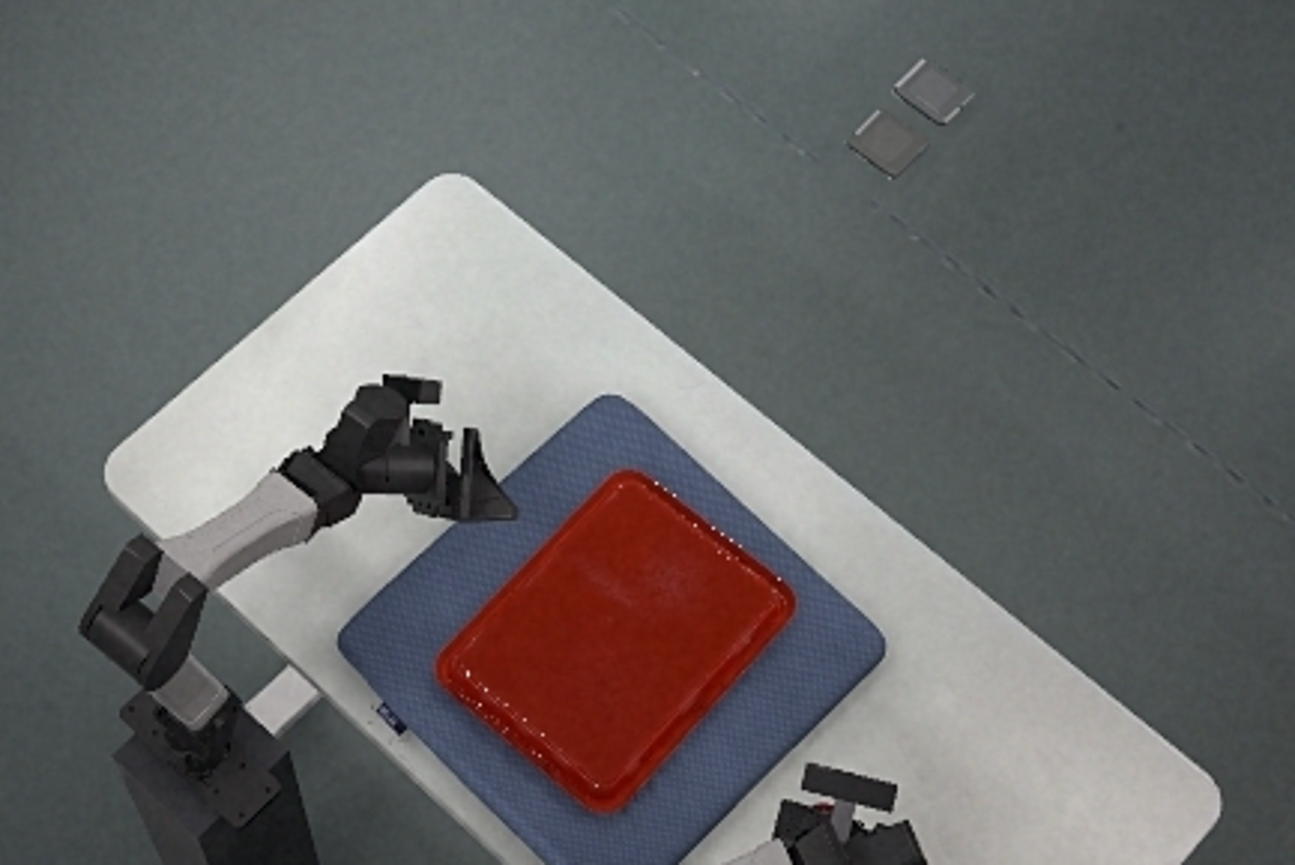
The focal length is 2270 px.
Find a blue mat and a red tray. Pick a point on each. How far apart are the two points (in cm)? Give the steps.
Blue mat: pixel (462, 570), depth ≈ 254.4 cm
Red tray: pixel (638, 650), depth ≈ 246.9 cm
Offset in the image plane ≈ 21.2 cm
Depth offset = 254.4 - 246.9 = 7.5 cm
Total distance = √(offset in the image plane² + depth offset²) = √(21.2² + 7.5²) = 22.5 cm
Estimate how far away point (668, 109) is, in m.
3.782
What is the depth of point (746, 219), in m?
3.683
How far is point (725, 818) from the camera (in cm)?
245.0
